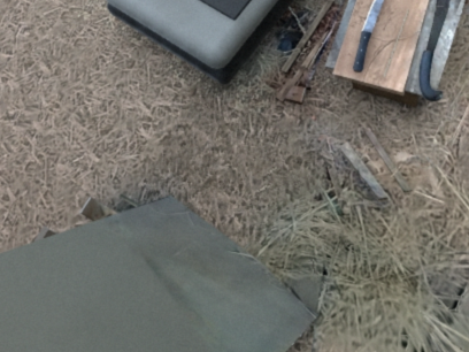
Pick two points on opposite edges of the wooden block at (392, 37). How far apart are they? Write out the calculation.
True size ~ 19.4 cm
Edges: (348, 25), (417, 44)
Apparent size = sqrt((417 - 348)**2 + (44 - 25)**2) = 72 px
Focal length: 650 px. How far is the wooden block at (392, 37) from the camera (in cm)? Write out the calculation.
Distance from the camera = focal length * true size / apparent size = 650 * 19.4 / 72 = 175.1 cm
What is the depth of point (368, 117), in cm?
190.2
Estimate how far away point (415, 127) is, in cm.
187.1
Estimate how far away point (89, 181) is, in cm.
193.9
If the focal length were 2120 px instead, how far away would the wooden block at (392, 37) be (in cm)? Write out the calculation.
Distance from the camera = focal length * true size / apparent size = 2120 * 19.4 / 72 = 571.2 cm
